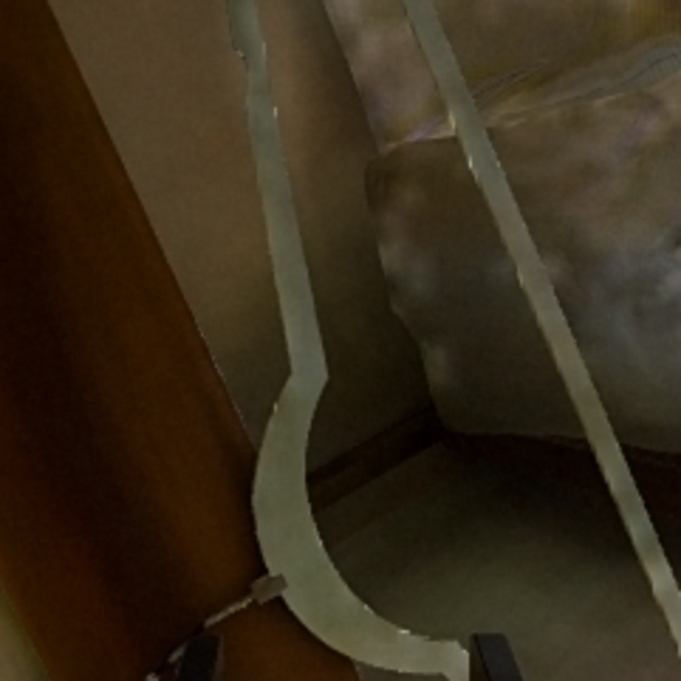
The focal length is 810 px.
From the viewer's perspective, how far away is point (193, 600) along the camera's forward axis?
0.948ft

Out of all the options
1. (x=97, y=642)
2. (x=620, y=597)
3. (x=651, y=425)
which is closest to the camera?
(x=97, y=642)

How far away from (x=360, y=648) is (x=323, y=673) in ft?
0.059

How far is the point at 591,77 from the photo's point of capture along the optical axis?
0.899 metres

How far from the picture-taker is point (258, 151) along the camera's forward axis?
10.69 inches

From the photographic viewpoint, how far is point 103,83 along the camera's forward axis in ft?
4.325

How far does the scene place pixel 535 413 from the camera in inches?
40.40

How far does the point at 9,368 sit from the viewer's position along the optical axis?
26.5 centimetres

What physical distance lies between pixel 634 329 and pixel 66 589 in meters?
0.660

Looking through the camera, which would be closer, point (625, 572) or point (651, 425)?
point (651, 425)

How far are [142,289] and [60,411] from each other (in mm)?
49

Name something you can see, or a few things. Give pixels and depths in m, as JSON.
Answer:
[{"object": "coat hanger", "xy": [317, 577], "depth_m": 0.295}]

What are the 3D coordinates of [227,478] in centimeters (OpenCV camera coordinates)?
(-4.1, 4.9, 29.2)

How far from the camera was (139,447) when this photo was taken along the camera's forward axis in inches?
11.05

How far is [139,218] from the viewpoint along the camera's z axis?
27.9 centimetres

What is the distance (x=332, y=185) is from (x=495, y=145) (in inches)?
22.81

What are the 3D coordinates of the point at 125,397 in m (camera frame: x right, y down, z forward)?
(-0.074, 0.019, 0.279)

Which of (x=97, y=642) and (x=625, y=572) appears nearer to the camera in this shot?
(x=97, y=642)
